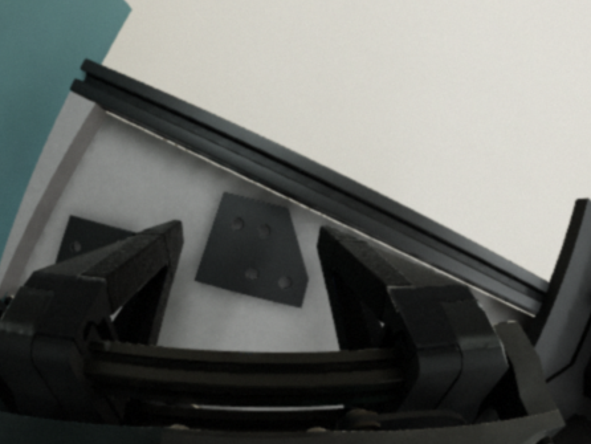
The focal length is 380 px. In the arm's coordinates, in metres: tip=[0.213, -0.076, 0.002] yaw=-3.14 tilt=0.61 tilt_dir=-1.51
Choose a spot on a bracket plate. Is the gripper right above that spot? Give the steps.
Bracket plate: at (268, 261)
Spot straight below the gripper: (249, 234)
Gap right in the image: about 0.011 m
Gap up in the image: about -0.014 m
Image right, in the arm's axes = (cos(yaw), sin(yaw)) = (cos(-3.14), sin(-3.14)) = (-1.000, -0.002)
Image up, in the arm's axes = (-sin(yaw), cos(yaw)) = (0.002, -1.000)
Move = gap right * image right + gap up * image up = 0.011 * (-1.000, -0.002) + (-0.014) * (0.002, -1.000) = (-0.011, 0.014) m
Goal = tip + move = (0.213, -0.076) + (-0.011, 0.014) = (0.202, -0.062) m
Distance to move = sqrt((-0.011)^2 + 0.014^2) = 0.018 m
Lined up (within 0.02 m)? 0.018 < 0.02, so yes
